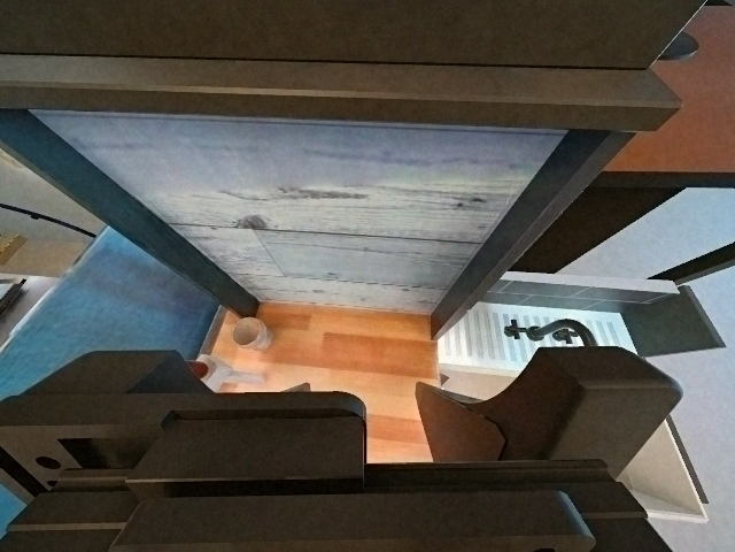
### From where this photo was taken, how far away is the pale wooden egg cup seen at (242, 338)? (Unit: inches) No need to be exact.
15 in.

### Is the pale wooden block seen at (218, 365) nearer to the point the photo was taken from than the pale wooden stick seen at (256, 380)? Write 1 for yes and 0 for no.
1

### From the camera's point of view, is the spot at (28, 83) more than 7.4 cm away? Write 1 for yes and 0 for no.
1

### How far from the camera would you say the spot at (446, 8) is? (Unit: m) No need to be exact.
0.09 m.

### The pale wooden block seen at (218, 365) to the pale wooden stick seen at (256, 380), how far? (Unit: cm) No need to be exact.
12 cm.

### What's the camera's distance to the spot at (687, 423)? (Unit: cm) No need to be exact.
79 cm.

